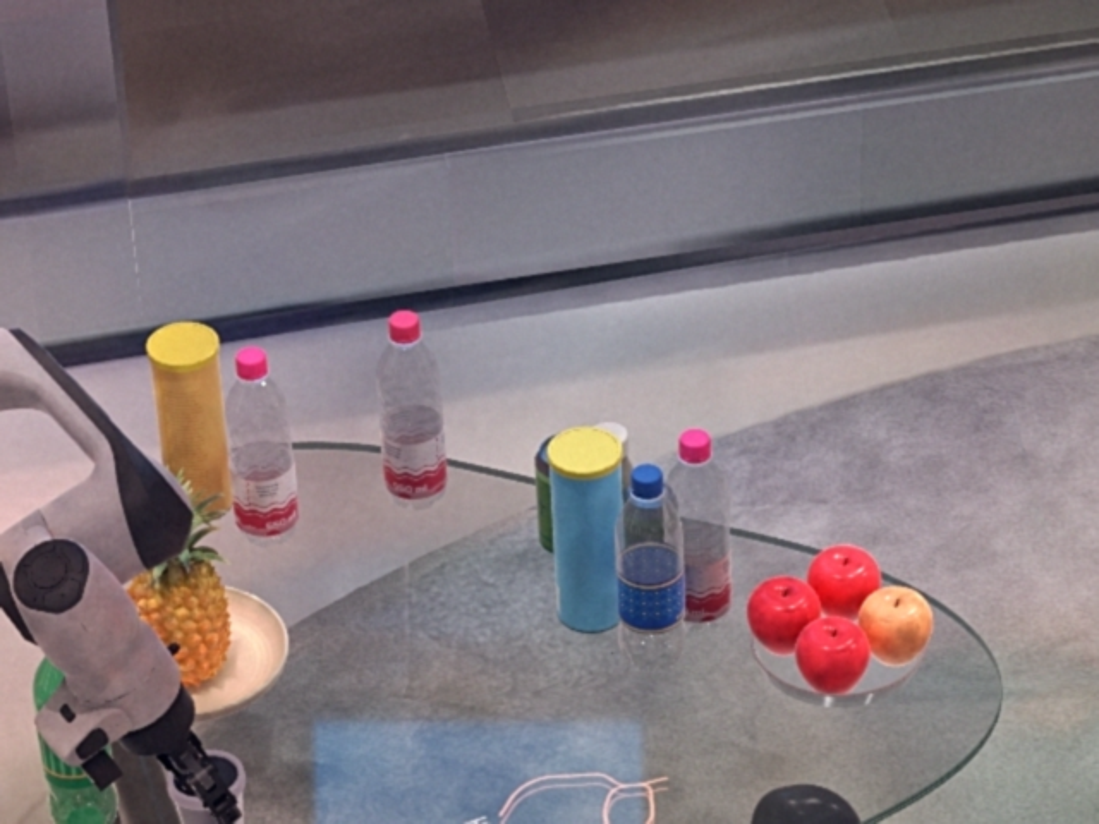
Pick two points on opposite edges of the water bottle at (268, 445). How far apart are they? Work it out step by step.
Actual span ≈ 6.2 cm
Endpoints: (228, 450), (291, 443)
Span in the image = √((291 − 228)² + (450 − 443)²) = 63 px
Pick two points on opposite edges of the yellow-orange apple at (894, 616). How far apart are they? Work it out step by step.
Actual span ≈ 7.3 cm
Endpoints: (881, 588), (913, 659)
Span in the image = √((913 − 881)² + (659 − 588)²) = 78 px
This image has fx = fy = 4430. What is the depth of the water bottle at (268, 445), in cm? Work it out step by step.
Depth = focal length × actual span / span in the image = 4430 × 6.2 / 63 = 436.0 cm
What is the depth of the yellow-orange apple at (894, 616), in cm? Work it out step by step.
Depth = focal length × actual span / span in the image = 4430 × 7.3 / 78 = 414.6 cm
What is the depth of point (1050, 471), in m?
5.08
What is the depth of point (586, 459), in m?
4.17
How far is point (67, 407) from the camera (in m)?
3.86
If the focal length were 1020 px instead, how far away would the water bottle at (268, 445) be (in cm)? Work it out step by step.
Depth = focal length × actual span / span in the image = 1020 × 6.2 / 63 = 100.4 cm
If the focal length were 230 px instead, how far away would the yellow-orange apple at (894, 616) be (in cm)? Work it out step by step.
Depth = focal length × actual span / span in the image = 230 × 7.3 / 78 = 21.5 cm
